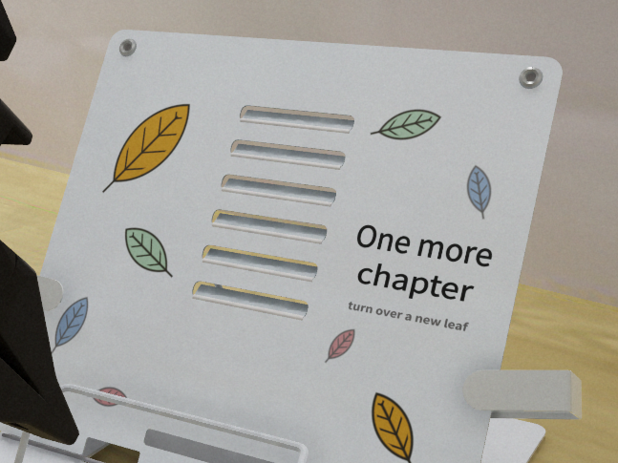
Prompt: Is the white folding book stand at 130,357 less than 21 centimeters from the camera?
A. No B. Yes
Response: A

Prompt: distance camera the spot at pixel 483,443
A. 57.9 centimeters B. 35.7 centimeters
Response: B

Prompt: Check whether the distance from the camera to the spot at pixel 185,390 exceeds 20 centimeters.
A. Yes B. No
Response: A

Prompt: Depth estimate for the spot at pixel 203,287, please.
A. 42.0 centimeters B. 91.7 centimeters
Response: A

